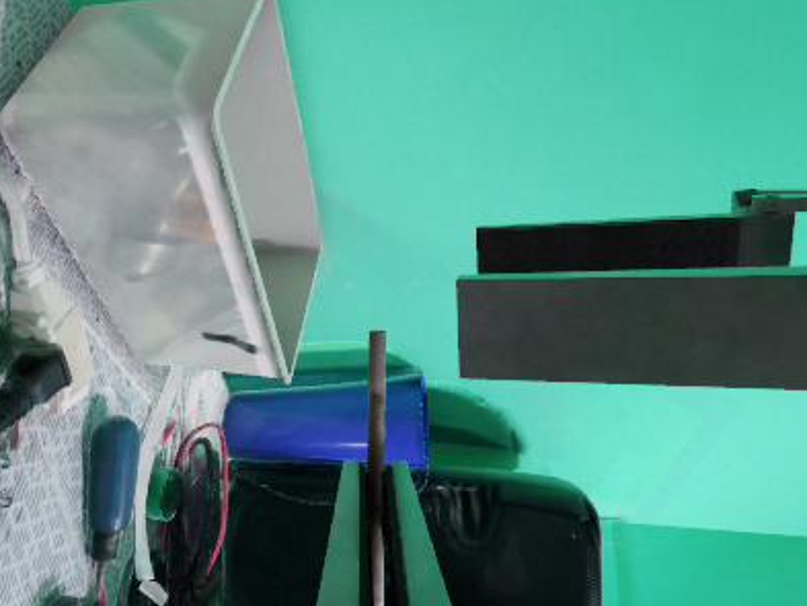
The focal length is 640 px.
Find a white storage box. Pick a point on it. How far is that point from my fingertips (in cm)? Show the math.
Where the fingertips would meet: pixel (375, 498), depth: about 19.4 cm
White storage box: pixel (212, 280), depth: about 28.8 cm
Ahead = object depth - fingertip depth = 28.8 - 19.4 = 9.4 cm
Right of the fingertips: about -7.0 cm
Down from the fingertips: about -7.2 cm
Total distance = sqrt(ahead^2 + right^2 + down^2) = sqrt(9.4^2 + (-7.0)^2 + (-7.2)^2) = 13.8 cm
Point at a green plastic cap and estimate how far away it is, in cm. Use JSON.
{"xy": [167, 506], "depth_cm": 39.1}
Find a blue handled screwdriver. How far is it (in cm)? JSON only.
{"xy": [124, 455], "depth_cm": 30.5}
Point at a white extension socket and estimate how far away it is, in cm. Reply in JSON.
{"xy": [60, 325], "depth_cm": 25.4}
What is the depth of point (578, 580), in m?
0.456
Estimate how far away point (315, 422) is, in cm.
47.7
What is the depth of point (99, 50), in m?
0.259
